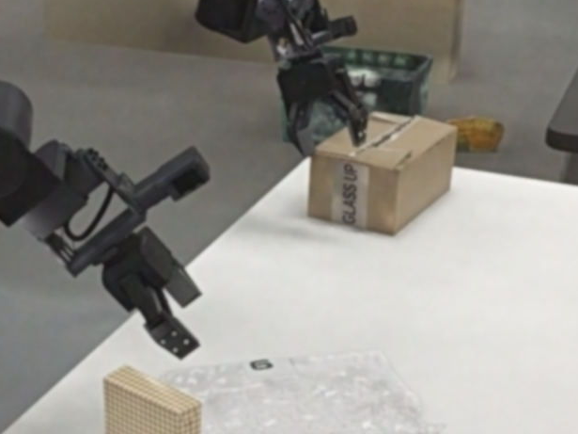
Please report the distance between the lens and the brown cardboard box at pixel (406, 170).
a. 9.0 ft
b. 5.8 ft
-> b. 5.8 ft
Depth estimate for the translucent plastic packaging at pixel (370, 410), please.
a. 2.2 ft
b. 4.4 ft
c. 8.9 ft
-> b. 4.4 ft
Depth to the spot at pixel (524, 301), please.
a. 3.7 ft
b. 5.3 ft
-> b. 5.3 ft
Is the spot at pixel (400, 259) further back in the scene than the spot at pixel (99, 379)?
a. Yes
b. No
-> a. Yes
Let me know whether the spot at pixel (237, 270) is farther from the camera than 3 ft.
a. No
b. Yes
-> b. Yes
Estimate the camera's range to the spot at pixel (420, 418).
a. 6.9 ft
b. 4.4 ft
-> b. 4.4 ft
